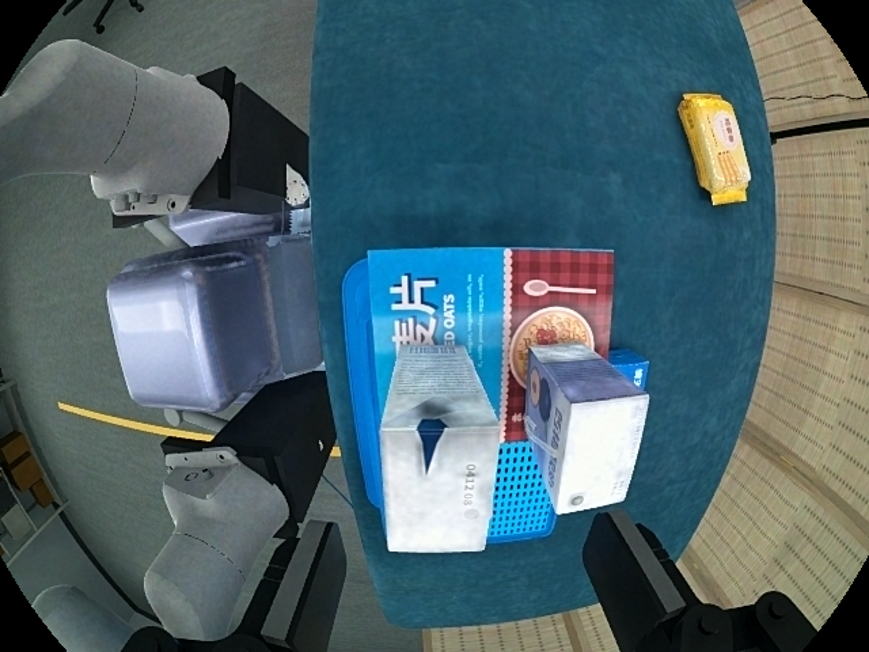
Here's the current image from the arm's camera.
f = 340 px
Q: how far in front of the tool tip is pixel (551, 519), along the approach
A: 20.8 centimeters
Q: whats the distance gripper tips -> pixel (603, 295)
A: 18.6 centimeters
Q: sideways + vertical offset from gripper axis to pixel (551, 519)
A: Right 12.4 centimeters and down 21.3 centimeters
